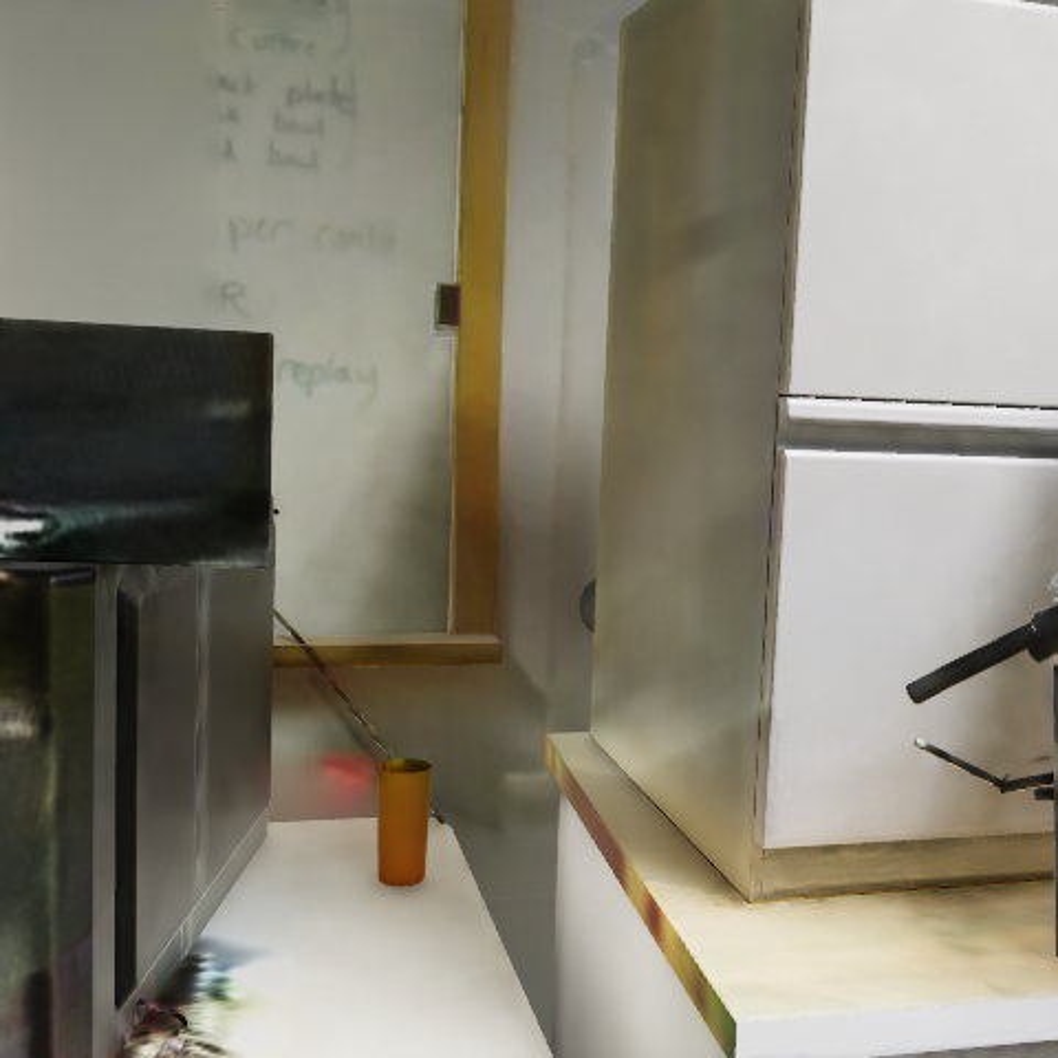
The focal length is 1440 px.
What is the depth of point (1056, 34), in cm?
97.0
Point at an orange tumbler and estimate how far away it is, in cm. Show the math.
Pixel: (397, 845)
Opposite edges: (404, 758), (404, 885)
Apparent span = 885 - 758 = 127 px
Physical span ≈ 13.0 cm
Distance from the camera = focal length × physical span / apparent span = 1440 × 13.0 / 127 = 147.4 cm
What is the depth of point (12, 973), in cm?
101.2
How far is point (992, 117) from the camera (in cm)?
96.3
